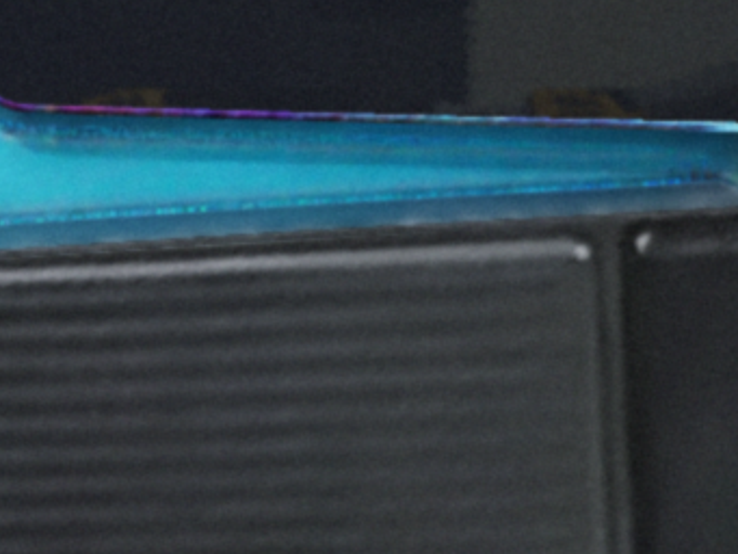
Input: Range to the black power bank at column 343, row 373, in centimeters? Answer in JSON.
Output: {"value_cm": 20.1}
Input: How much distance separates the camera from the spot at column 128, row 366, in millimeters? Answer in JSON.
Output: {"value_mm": 200}
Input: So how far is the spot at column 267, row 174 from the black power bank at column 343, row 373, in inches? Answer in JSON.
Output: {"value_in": 1.4}
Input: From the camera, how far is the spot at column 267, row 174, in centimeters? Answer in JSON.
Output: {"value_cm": 22.1}
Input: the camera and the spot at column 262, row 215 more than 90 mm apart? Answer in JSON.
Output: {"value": true}
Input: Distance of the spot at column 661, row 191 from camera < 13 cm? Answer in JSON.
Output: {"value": false}
